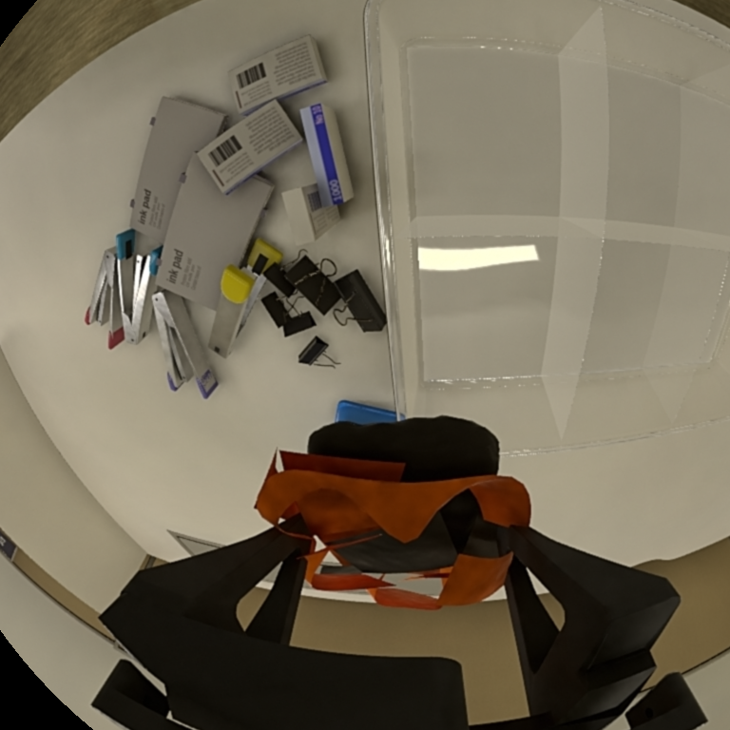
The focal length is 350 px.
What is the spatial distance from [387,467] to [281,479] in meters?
0.034

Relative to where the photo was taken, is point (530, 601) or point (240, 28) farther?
point (240, 28)

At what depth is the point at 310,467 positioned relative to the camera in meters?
0.116

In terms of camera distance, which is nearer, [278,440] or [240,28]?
[240,28]

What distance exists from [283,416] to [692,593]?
84.6 centimetres

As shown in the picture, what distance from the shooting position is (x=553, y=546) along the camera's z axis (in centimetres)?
7.8

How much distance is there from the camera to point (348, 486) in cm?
9.6

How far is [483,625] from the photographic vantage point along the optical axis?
0.489 metres

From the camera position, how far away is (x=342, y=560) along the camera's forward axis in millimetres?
158

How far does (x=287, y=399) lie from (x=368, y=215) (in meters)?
0.158

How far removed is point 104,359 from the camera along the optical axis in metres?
0.295

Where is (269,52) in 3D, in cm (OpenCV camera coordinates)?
(-6.1, -16.8, 13.2)

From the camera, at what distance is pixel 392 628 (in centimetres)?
51.8

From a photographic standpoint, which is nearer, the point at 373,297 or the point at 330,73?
the point at 330,73

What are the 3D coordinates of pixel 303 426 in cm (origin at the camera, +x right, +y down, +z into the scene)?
(-5.3, 5.2, 29.2)

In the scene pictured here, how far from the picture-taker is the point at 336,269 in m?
0.207

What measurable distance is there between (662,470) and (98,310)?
0.592 m
